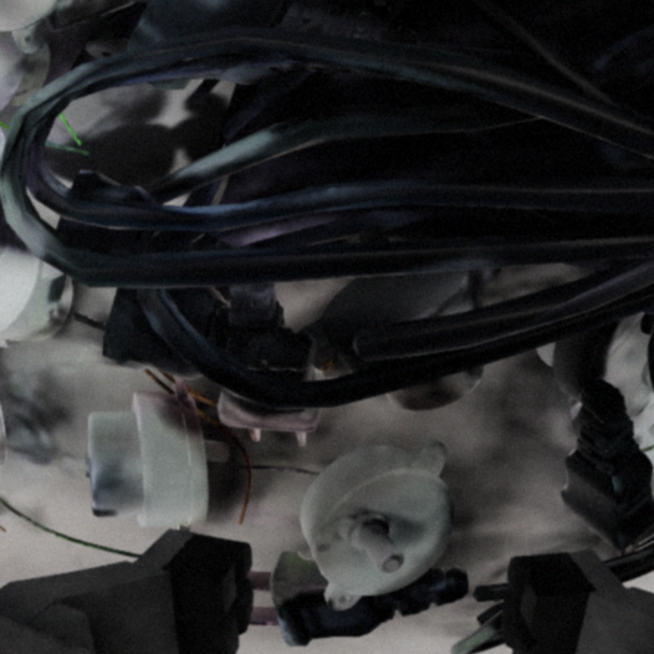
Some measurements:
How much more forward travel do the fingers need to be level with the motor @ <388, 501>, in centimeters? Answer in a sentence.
Along where the gripper points, the separation between its tips and the motor @ <388, 501> is 1.6 cm.

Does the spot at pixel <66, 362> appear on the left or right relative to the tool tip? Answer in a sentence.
To line up with the spot at pixel <66, 362>, the gripper must shift left.

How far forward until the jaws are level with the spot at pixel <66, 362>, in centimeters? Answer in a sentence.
Depth-wise, along the approach, the spot at pixel <66, 362> lies in front of the fingers by 4.8 cm.

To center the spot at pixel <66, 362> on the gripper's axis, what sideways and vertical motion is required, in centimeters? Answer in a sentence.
In the tool frame, pointing the fingers straight at the spot at pixel <66, 362> calls for a shift of 9.4 cm to the left and 3.2 cm up.

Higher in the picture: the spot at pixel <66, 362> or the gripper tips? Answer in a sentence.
The spot at pixel <66, 362> is higher in the picture.

